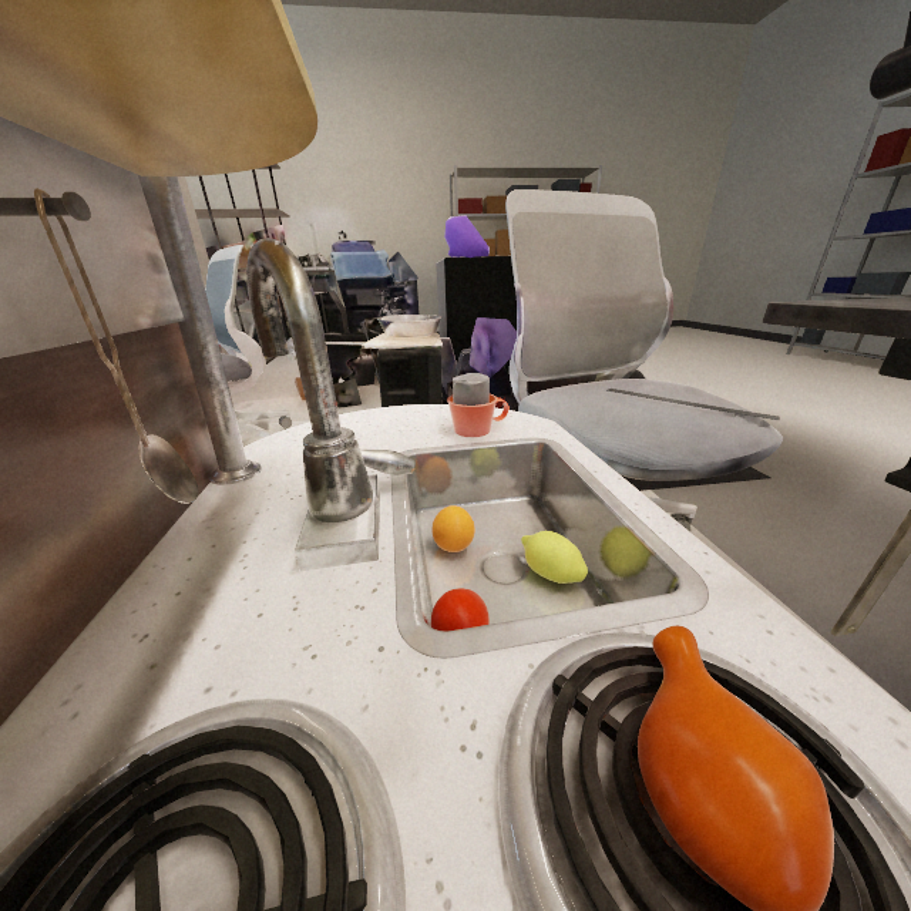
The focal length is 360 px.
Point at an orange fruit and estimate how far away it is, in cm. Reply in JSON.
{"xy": [457, 535], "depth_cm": 32.9}
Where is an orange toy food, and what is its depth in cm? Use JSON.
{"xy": [708, 762], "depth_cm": 10.4}
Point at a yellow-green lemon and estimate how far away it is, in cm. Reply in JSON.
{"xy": [568, 565], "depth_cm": 29.3}
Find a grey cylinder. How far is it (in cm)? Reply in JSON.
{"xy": [463, 393], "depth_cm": 40.9}
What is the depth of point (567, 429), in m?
0.726
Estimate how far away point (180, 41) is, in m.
0.112
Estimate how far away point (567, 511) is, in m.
0.361
